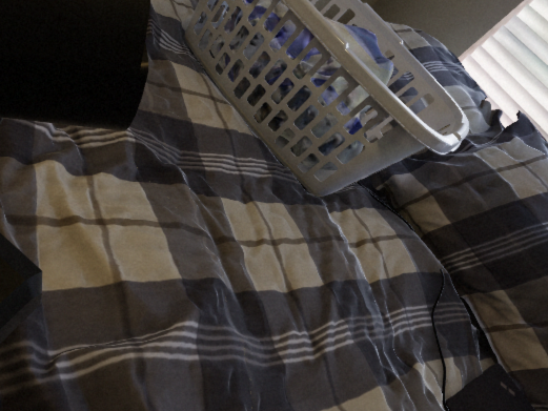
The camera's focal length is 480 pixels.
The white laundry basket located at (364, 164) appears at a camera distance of 0.89 meters.
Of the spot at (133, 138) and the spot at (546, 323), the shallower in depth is the spot at (133, 138).
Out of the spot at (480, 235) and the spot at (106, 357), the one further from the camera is the spot at (480, 235).
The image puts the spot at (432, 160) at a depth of 1.21 meters.
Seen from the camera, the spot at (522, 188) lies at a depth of 1.12 meters.
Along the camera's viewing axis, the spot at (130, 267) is 0.49 meters out.
